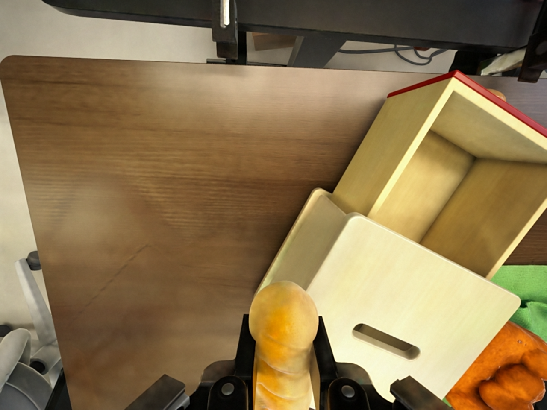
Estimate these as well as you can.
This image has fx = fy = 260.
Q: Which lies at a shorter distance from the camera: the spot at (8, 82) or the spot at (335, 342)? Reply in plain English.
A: The spot at (335, 342) is closest.
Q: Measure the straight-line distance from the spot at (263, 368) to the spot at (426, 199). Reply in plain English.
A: About 23 centimeters.
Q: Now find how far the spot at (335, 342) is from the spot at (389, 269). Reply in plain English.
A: About 7 centimeters, straight-line.
